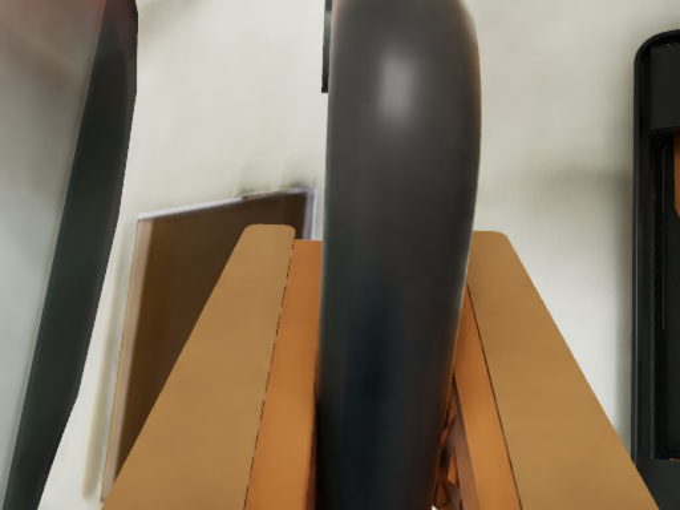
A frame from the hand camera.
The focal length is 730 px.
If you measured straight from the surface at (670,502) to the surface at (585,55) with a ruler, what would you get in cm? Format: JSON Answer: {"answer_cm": 14.7}
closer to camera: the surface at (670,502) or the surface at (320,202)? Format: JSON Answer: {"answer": "surface at (670,502)"}
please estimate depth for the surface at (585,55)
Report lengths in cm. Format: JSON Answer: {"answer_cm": 25.2}
